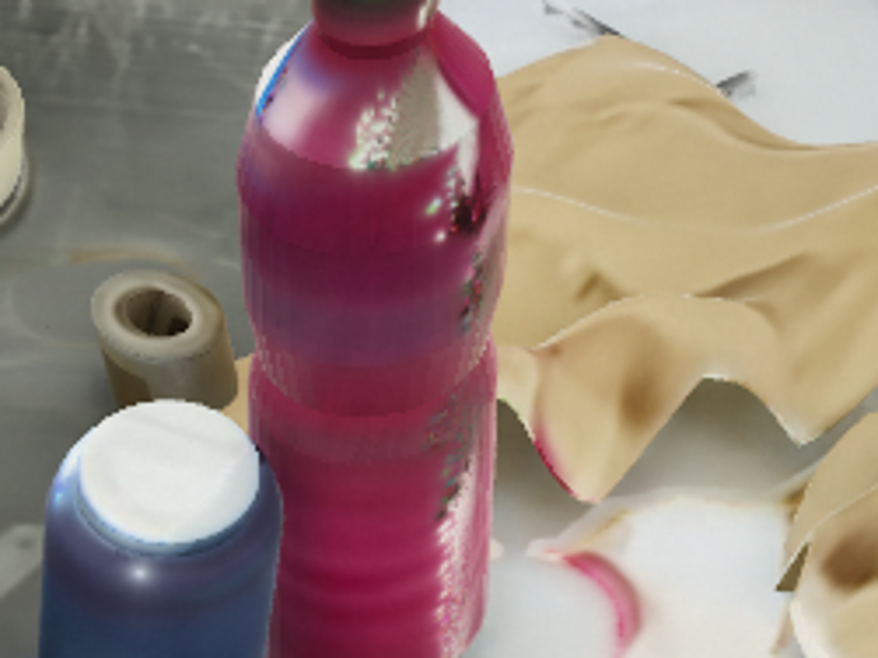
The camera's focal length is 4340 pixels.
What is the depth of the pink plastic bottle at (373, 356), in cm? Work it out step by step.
Real size: about 7.3 cm
Edge pixels: (252, 363), (495, 350)
Size in the image = sqrt((495 - 252)^2 + (363 - 350)^2) = 243 px
Distance = focal length * real size / size in the image = 4340 * 7.3 / 243 = 130.4 cm
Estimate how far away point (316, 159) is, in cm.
121.5
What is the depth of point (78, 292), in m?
1.508
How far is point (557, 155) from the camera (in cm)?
150.7
